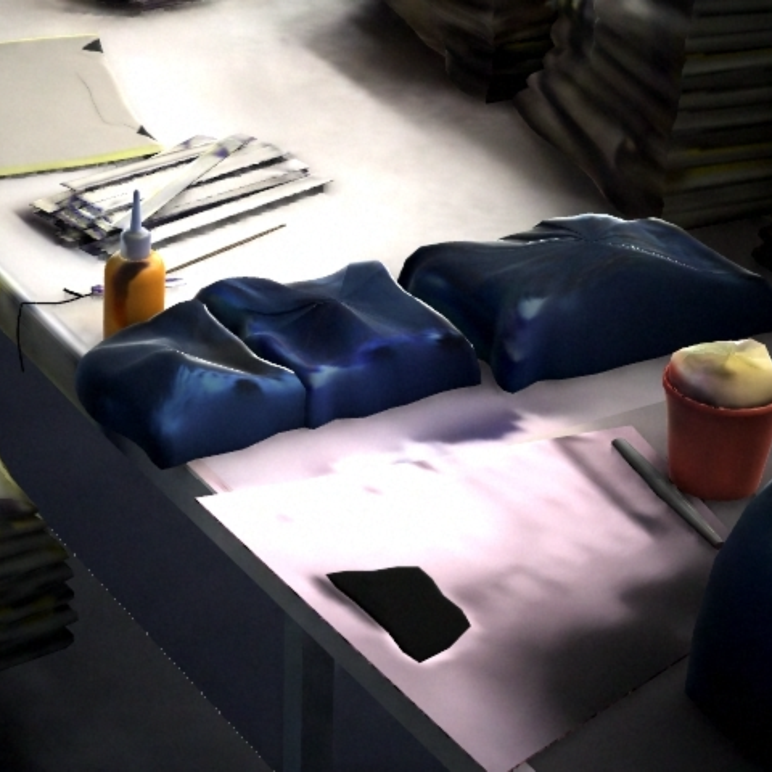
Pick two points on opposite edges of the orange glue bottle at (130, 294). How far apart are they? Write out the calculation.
Physical size ≈ 6.7 cm
Opposite edges: (102, 294), (165, 294)
Apparent size = 165 - 102 = 63 px
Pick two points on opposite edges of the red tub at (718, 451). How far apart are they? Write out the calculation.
Physical size ≈ 15.7 cm
Opposite edges: (723, 341), (734, 500)
Apparent size = √((734 - 723)² + (500 - 341)²) = 159 px
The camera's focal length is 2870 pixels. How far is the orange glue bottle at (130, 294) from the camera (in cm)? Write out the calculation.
Distance from the camera = focal length × physical size / apparent size = 2870 × 6.7 / 63 = 305.2 cm
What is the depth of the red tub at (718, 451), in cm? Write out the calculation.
Distance from the camera = focal length × physical size / apparent size = 2870 × 15.7 / 159 = 283.4 cm
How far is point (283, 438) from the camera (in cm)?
294.2
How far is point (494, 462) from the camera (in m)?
2.89
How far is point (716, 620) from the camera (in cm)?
247.7
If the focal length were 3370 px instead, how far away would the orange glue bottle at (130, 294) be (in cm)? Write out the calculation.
Distance from the camera = focal length × physical size / apparent size = 3370 × 6.7 / 63 = 358.4 cm
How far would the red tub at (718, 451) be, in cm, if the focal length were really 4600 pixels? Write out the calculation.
Distance from the camera = focal length × physical size / apparent size = 4600 × 15.7 / 159 = 454.2 cm
